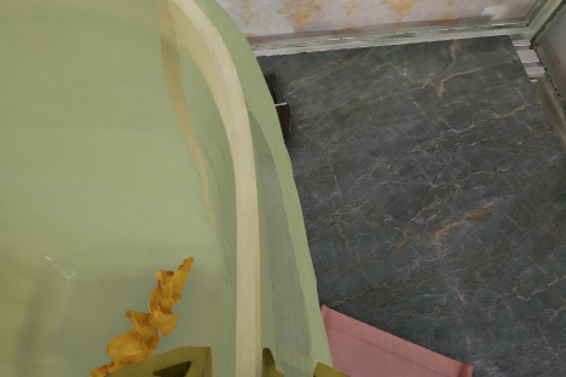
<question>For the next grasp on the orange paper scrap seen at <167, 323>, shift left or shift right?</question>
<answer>left</answer>
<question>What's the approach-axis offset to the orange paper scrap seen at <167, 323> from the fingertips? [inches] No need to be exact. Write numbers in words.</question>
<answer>eight inches</answer>
